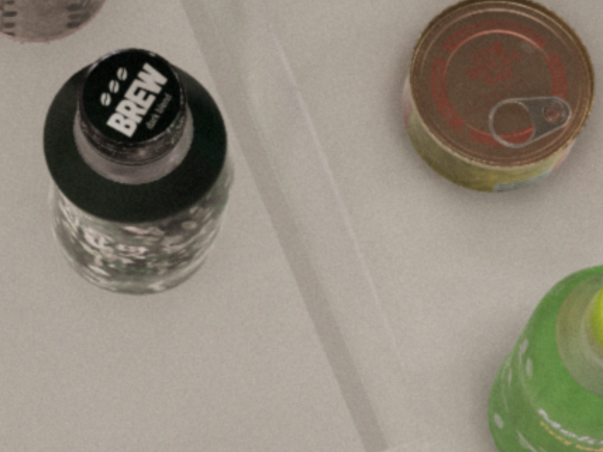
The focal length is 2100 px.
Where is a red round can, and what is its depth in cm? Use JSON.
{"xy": [490, 83], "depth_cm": 84.2}
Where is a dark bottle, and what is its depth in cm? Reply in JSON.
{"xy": [117, 252], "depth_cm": 77.6}
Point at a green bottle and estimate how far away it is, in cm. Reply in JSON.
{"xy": [576, 437], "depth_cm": 73.9}
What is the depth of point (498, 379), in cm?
80.3
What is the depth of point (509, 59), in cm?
84.6
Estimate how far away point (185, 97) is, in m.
0.715
